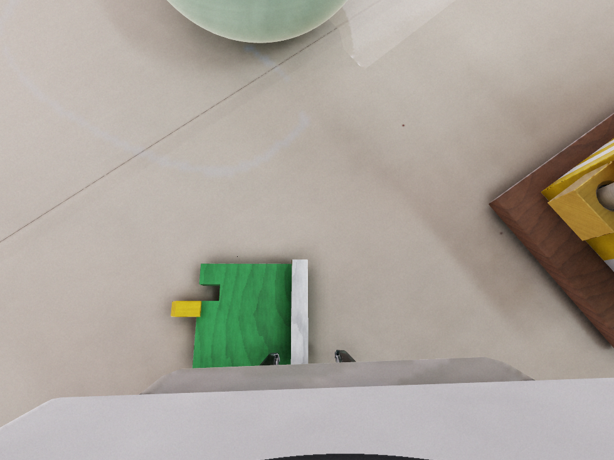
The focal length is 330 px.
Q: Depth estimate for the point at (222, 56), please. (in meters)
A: 0.195 meters
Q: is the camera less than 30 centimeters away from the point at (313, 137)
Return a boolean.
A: True
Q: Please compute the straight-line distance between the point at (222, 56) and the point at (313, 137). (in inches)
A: 3.0 inches
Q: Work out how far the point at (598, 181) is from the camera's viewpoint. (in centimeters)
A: 12.6 centimeters
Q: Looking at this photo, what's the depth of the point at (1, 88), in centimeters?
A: 18.5 centimeters
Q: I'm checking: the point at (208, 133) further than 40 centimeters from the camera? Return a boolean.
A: False
